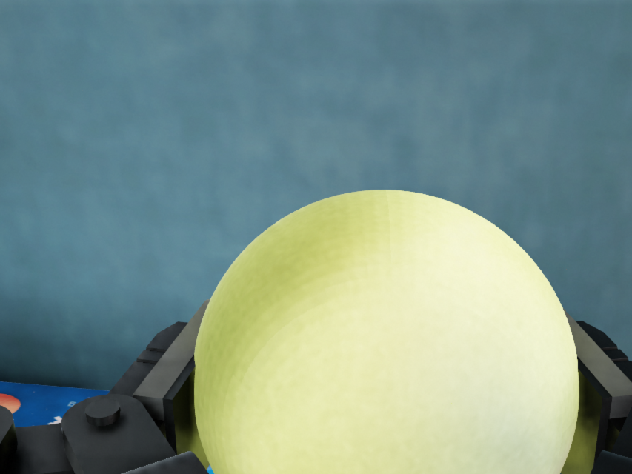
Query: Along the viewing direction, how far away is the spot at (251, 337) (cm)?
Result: 12.8
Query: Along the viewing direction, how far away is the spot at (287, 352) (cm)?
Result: 12.4
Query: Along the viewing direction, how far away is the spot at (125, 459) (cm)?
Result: 11.8
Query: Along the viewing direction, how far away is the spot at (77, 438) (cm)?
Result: 12.2
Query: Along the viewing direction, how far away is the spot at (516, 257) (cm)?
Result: 13.6
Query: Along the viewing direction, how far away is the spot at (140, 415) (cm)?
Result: 12.7
